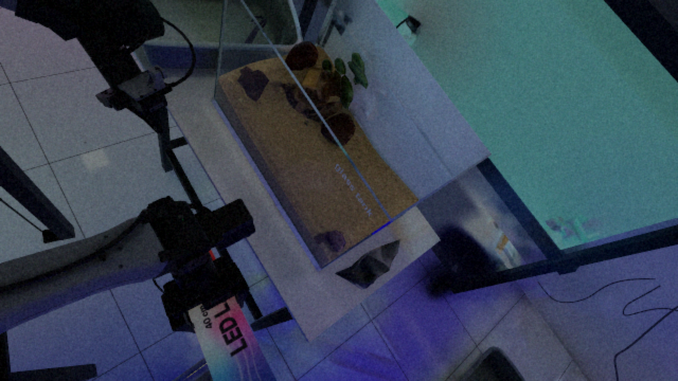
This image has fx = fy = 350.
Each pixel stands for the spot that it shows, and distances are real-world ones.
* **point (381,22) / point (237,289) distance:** 0.619 m
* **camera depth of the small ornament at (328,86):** 0.831 m
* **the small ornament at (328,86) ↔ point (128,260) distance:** 0.607 m
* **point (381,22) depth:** 0.763 m
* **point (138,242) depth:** 0.364 m
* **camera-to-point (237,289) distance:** 0.553 m
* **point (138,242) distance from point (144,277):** 0.043 m
